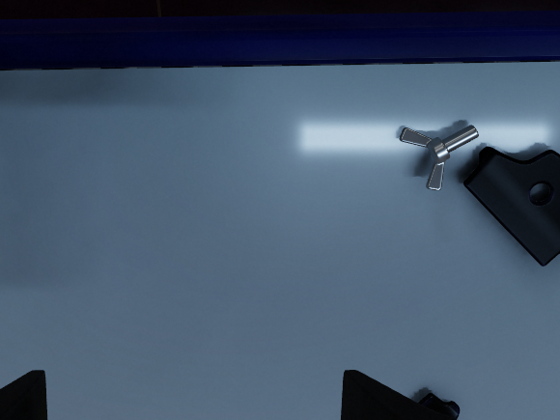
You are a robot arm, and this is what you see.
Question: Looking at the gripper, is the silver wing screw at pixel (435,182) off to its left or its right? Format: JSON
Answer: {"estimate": "right"}

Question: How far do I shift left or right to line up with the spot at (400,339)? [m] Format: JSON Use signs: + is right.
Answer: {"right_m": 0.079}

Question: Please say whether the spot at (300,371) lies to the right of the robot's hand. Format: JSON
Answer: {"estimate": true}

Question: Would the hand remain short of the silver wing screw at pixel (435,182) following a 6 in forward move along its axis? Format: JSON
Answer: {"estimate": false}

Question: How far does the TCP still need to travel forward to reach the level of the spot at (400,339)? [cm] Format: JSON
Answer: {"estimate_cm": 12.9}

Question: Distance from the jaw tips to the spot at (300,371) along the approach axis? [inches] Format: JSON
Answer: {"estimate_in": 5.1}

